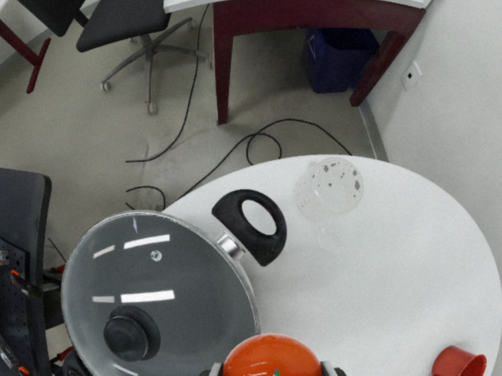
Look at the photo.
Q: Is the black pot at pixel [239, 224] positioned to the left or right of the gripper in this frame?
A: Left
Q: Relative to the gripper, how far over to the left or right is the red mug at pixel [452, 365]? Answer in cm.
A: Right: 32.5cm
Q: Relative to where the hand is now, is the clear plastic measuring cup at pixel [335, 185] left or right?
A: Right
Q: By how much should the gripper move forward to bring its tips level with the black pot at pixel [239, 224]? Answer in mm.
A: Approximately 93mm
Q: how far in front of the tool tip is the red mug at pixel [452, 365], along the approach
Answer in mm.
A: Approximately 155mm
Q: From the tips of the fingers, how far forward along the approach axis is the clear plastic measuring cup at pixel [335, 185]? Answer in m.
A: Approximately 0.118m
